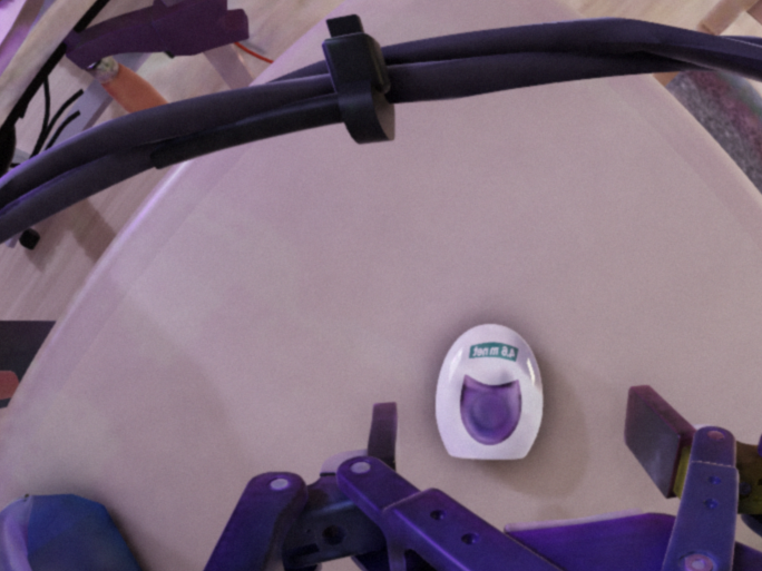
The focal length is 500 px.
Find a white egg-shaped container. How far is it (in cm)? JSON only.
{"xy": [488, 372], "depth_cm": 18.0}
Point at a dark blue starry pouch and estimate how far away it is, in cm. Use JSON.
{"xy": [40, 549], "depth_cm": 14.7}
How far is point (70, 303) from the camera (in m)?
0.198
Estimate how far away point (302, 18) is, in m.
0.947
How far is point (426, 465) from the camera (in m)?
0.201
